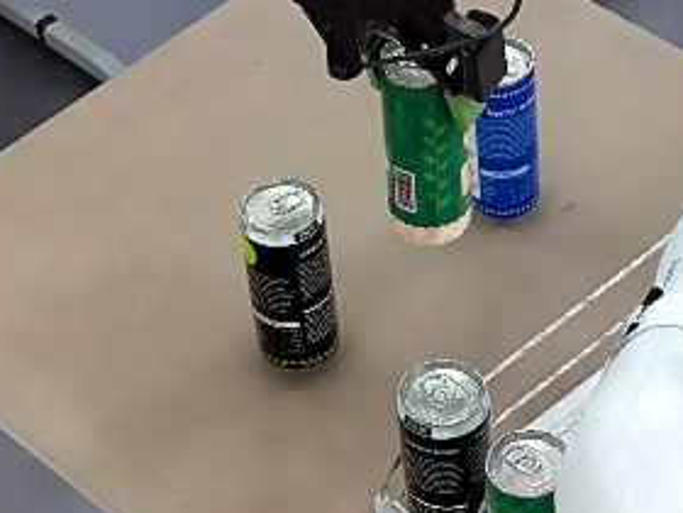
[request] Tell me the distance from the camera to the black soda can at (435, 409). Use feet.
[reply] around 5.1 feet
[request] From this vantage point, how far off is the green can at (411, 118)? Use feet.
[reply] around 5.1 feet
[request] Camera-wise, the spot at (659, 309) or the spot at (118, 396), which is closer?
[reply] the spot at (659, 309)
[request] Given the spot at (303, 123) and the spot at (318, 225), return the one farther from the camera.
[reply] the spot at (303, 123)
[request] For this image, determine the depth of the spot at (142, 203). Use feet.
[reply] around 6.3 feet
